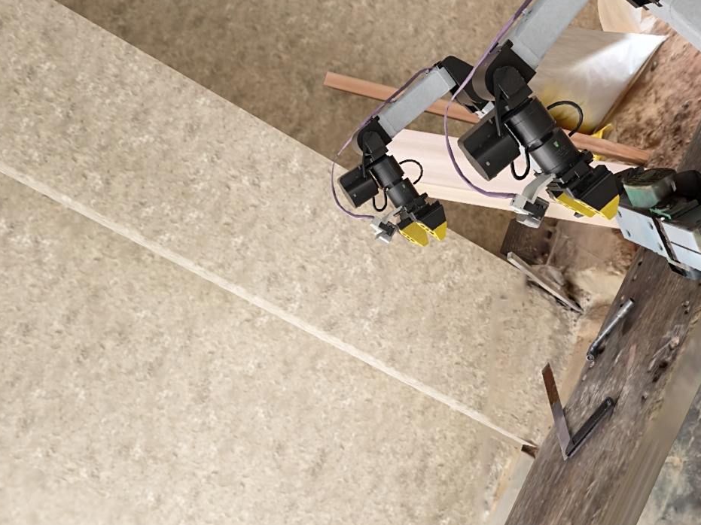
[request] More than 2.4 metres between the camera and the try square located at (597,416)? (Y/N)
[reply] N
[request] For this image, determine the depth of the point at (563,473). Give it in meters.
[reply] 1.41 metres
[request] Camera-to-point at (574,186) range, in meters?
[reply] 1.13 metres
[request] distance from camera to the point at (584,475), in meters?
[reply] 1.35 metres
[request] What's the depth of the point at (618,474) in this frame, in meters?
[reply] 1.27 metres
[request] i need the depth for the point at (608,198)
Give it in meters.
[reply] 1.13 metres
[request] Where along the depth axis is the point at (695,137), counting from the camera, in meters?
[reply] 1.57 metres
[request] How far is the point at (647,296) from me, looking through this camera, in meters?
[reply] 1.44 metres
